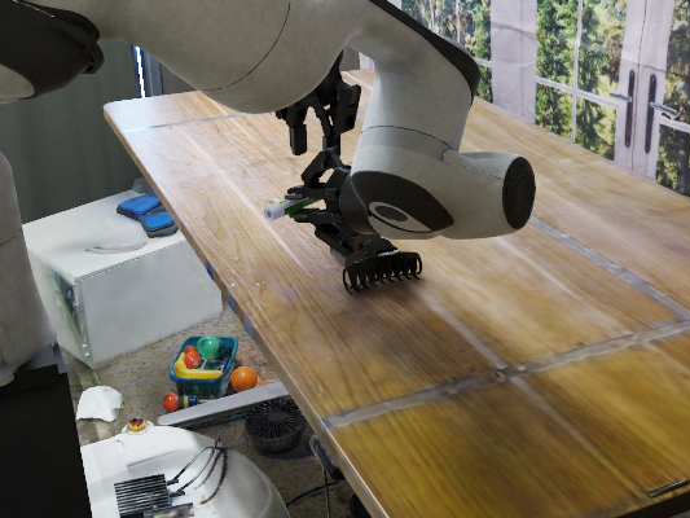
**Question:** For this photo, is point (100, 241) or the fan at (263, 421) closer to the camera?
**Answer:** The fan at (263, 421) is nearer the lens.

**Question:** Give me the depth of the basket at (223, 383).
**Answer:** I'd estimate 8.0 ft.

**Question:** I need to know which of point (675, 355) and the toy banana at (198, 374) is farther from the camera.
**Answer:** The toy banana at (198, 374) sits farther back.

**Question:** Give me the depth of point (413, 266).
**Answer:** Point (413, 266) sits about 3.9 ft away.

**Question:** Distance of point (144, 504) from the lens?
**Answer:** Depth: 5.1 ft.

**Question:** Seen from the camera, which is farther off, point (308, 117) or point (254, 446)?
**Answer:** Point (254, 446), I'd say.

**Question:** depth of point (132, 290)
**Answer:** Estimated at 8.6 ft.

